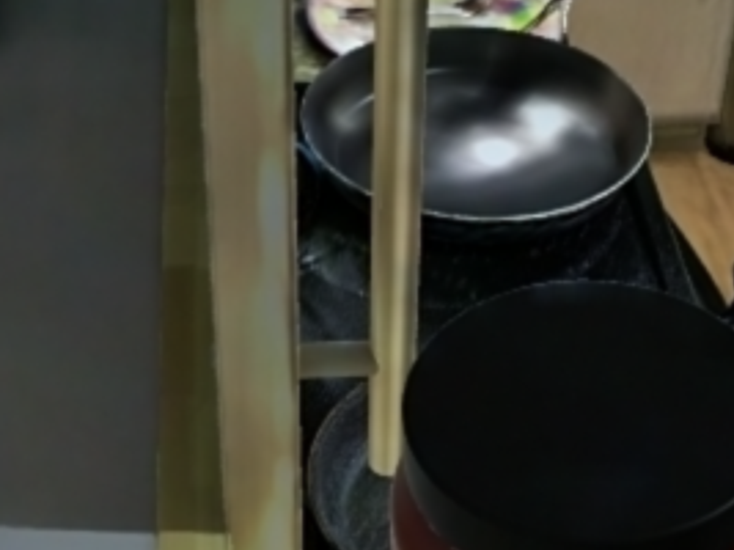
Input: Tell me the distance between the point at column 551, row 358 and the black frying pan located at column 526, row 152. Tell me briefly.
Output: Somewhere around 1.32 meters.
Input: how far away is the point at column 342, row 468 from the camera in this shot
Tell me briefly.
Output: That's 1.29 meters.
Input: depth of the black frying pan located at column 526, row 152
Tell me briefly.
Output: The depth is 1.63 meters.
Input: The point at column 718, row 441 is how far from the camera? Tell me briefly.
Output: 0.29 meters or so.
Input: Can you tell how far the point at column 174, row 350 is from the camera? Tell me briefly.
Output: About 0.49 meters from the camera.
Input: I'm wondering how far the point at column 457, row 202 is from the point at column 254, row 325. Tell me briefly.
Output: Looks like 1.17 meters.
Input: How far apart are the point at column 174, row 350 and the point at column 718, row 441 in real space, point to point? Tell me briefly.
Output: approx 0.23 meters
